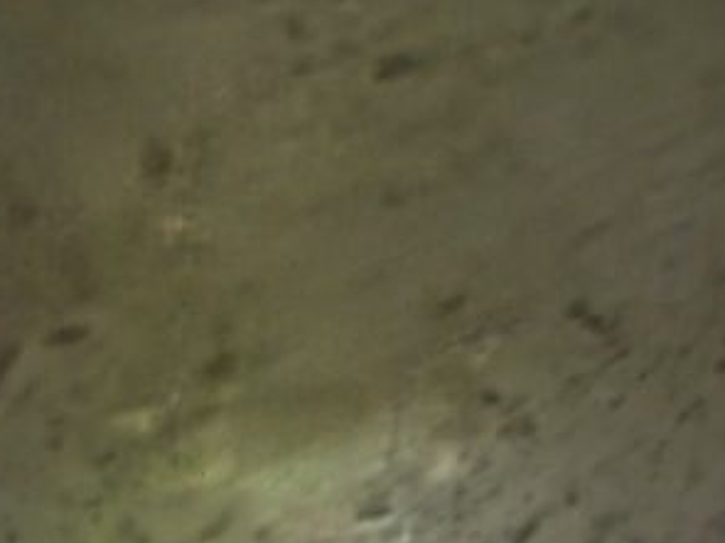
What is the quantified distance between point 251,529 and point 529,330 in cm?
9.2

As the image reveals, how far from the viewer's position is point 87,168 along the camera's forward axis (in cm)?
60.6

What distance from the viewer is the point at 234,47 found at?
600 millimetres

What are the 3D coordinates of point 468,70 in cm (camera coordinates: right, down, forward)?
(2.6, -4.9, 62.8)

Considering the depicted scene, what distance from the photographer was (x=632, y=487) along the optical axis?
29.06 inches

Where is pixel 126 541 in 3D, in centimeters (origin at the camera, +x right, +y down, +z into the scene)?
(-6.2, 7.1, 68.2)

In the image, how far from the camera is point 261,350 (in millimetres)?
659

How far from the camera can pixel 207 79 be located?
603mm

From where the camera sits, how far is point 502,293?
26.61 inches

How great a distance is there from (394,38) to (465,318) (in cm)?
9.4

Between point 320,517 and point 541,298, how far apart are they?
86 millimetres

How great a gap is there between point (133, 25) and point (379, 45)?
6.2 centimetres

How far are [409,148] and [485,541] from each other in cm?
14.4

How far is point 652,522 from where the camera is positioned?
2.460 ft

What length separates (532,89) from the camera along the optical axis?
2.095 feet

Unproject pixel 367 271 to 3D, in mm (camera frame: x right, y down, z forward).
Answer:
(1, 0, 655)

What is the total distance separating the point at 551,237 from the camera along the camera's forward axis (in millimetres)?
670

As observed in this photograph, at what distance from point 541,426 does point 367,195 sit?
105 millimetres
